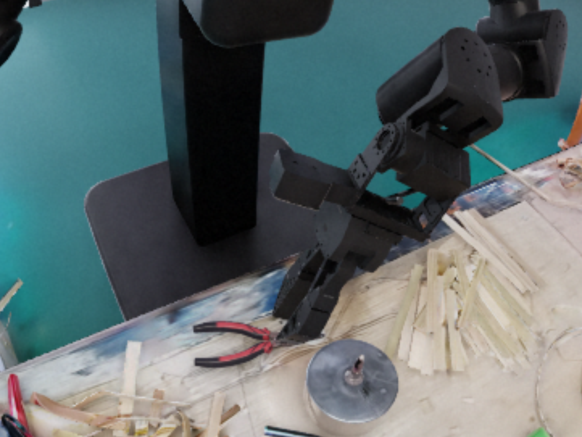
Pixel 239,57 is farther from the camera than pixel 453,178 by 37 cm.
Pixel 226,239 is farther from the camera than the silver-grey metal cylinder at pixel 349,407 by 64 cm.
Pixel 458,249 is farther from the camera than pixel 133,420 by 22 cm.
